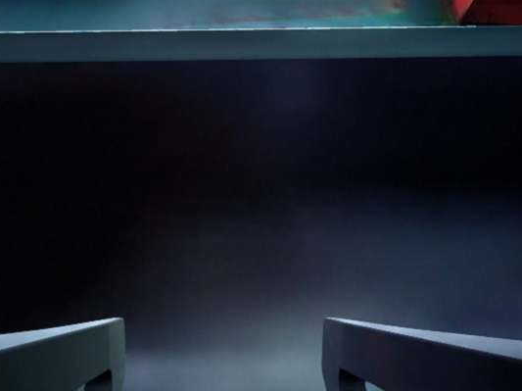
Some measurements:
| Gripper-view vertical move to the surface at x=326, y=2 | Up |
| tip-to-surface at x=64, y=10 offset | 12.2 centimeters left, then 14.0 centimeters up, then 28.1 centimeters forward |
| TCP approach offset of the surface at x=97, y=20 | 27.4 centimeters |
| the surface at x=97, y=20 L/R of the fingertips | Left |
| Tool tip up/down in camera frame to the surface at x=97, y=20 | Up |
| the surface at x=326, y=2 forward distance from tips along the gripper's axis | 28.7 centimeters |
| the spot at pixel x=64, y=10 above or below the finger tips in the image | Above |
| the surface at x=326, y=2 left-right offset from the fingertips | 9.0 centimeters right |
